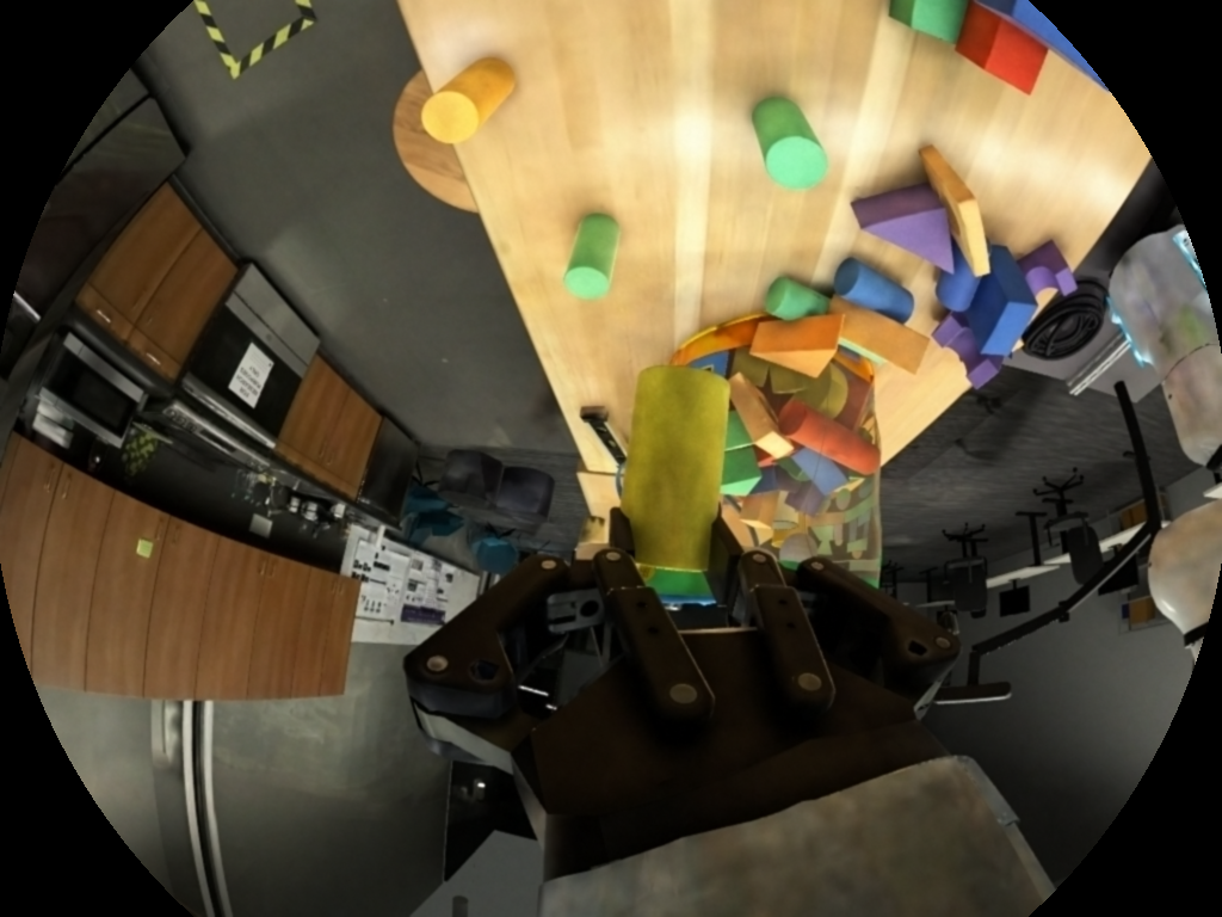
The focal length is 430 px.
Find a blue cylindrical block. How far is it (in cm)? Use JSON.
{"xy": [857, 289], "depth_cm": 30.7}
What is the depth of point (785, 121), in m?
0.182
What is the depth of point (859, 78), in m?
0.166
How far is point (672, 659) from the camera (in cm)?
7.5
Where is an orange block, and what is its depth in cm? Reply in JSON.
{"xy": [812, 336], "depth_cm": 33.8}
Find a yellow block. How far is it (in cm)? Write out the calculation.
Pixel: (668, 434)
Opposite edges: (660, 568), (688, 365)
Apparent span = √((688 − 660)² + (568 − 365)²) = 205 px
Real span ≈ 7.3 cm
Depth = focal length × real span / apparent span = 430 × 7.3 / 205 = 15.3 cm
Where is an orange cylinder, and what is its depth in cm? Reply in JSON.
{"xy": [489, 74], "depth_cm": 18.4}
